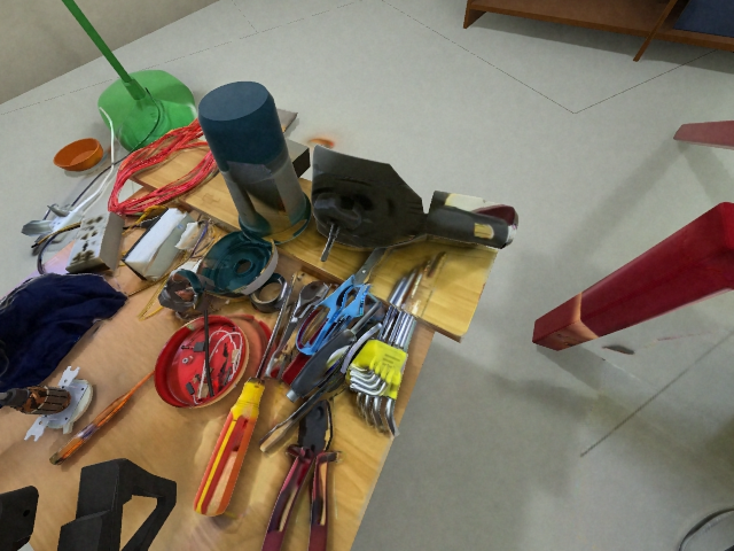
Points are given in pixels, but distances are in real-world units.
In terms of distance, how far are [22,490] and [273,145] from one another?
32.0cm

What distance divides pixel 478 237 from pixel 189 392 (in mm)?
409

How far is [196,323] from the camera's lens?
0.378 metres

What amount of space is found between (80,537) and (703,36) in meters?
1.963

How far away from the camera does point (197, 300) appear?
1.227 feet

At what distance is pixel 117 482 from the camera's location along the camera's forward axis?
141mm

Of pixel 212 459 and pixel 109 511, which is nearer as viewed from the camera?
pixel 109 511

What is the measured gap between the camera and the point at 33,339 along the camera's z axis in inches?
14.37

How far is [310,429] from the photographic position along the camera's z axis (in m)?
0.308

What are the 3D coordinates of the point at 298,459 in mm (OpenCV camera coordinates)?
(-71, 191, 292)

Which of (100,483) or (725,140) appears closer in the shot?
(100,483)

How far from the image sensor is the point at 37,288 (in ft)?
1.245

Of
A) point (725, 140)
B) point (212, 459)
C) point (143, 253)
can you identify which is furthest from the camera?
point (725, 140)

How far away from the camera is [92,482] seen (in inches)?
5.56

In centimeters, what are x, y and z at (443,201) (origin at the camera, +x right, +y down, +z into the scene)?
(9.8, -9.5, 36.2)

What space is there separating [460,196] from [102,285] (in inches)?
21.03

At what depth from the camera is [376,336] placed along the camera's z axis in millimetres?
353
